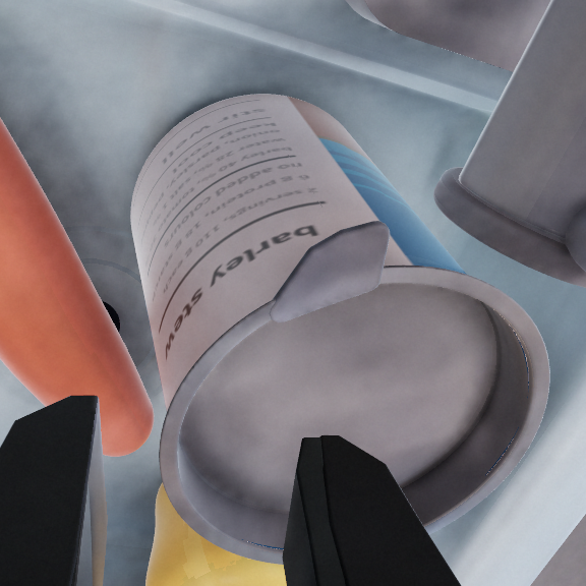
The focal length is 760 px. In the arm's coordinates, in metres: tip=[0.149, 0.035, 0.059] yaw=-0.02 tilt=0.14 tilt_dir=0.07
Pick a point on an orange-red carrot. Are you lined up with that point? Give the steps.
Orange-red carrot: pixel (1, 211)
Spot straight below the gripper: (180, 422)
Offset right in the image ≈ -0.031 m
Offset up in the image ≈ 0.020 m
Image right, in the arm's axes = (cos(yaw), sin(yaw)) = (cos(-0.02), sin(-0.02)) = (1.000, -0.020)
Image up, in the arm's axes = (-sin(yaw), cos(yaw)) = (0.020, 1.000)
Move = offset right × image right + offset up × image up = -0.031 × (1.000, -0.020) + 0.020 × (0.020, 1.000) = (-0.031, 0.021) m
New position = tip + move = (0.149, 0.035) + (-0.031, 0.021) = (0.118, 0.056) m
Length of the move = √((-0.031)² + 0.021²) = 0.037 m
Lined up (within 0.02 m)? 0.037 ≥ 0.02, so no
